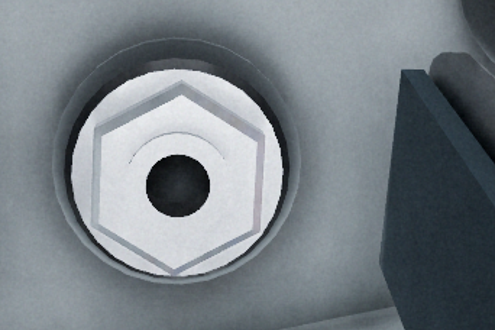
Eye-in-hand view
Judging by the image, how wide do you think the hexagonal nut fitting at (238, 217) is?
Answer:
2.9 centimetres
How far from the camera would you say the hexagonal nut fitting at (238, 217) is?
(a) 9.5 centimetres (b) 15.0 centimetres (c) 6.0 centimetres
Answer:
a
